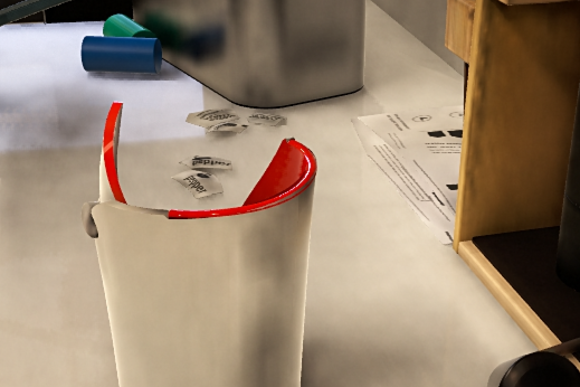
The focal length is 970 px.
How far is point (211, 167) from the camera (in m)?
0.64
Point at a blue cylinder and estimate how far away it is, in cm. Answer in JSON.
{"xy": [141, 55], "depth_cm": 79.2}
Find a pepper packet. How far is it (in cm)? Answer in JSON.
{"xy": [205, 185], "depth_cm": 60.9}
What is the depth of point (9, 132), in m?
0.69
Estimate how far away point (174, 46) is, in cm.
81.6
